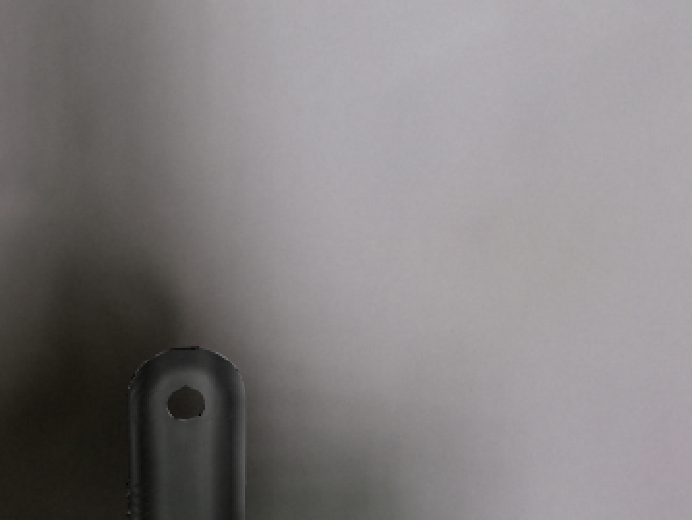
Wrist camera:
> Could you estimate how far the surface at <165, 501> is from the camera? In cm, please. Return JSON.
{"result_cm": 8.5}
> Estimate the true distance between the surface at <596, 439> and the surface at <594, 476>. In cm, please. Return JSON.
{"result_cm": 0.6}
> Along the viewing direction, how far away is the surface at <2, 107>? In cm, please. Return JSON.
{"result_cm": 11.2}
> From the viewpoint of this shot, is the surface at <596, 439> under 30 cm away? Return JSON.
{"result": true}
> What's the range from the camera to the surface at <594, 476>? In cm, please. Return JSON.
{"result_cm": 14.1}
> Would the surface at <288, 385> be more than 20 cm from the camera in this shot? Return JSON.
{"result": false}
